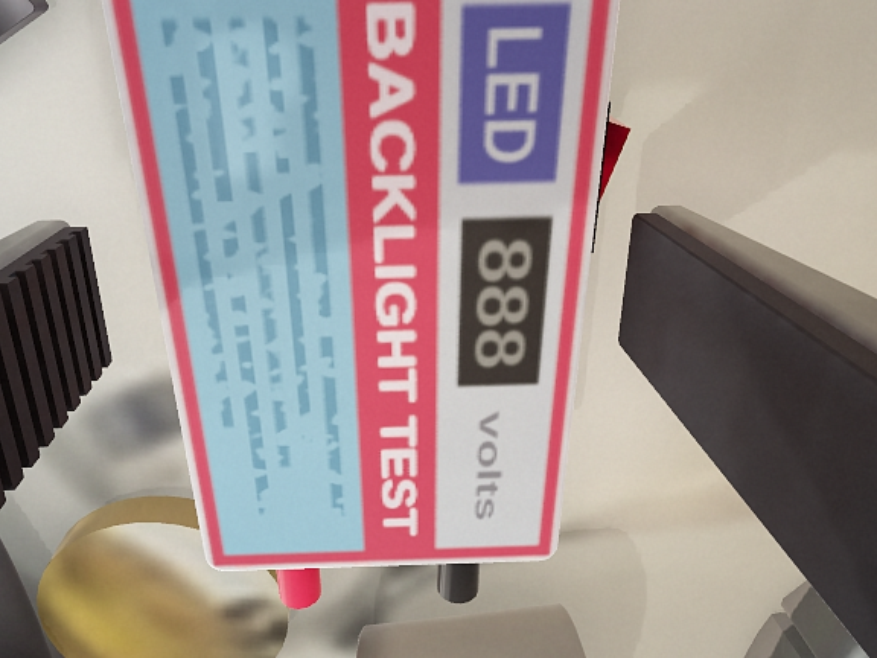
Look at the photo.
> The gripper must shift which way to line up with the spot at (271, 617), left or right?
The side of the gripper that the spot at (271, 617) is on is the left.
> What's the camera depth reading for the spot at (271, 617) (millimeters)?
As far as I can tell, the spot at (271, 617) is 151 millimetres from the camera.
> How far are you from the spot at (783, 608)? Measure from the fingertips. In millimeters, please.
Measured at the fingertips, my distance to the spot at (783, 608) is 130 millimetres.
